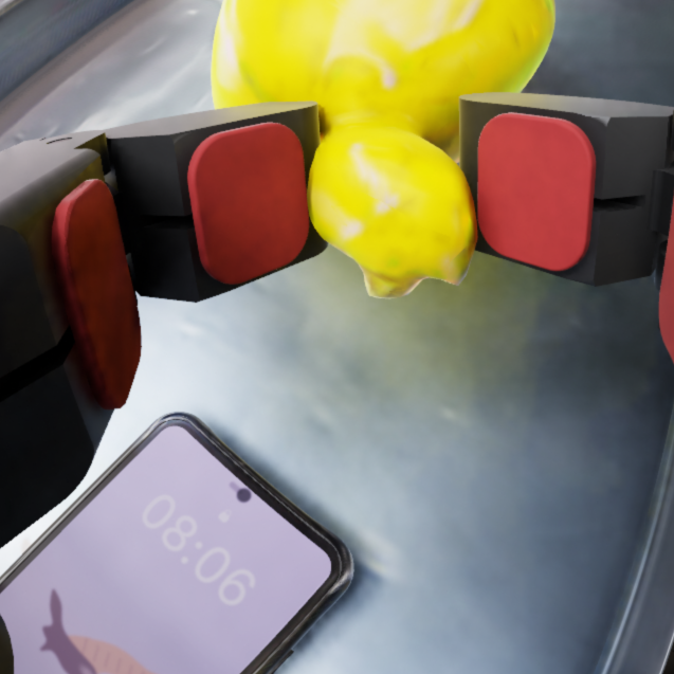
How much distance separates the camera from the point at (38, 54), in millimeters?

299 mm

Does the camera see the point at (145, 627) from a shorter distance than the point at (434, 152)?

No

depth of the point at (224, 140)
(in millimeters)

110 mm

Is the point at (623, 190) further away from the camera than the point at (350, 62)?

No

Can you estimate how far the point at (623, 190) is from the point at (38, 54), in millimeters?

358 mm

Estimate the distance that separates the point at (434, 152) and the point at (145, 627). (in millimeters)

155 mm

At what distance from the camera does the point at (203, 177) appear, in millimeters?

110 mm

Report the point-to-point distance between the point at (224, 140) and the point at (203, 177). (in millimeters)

9 mm

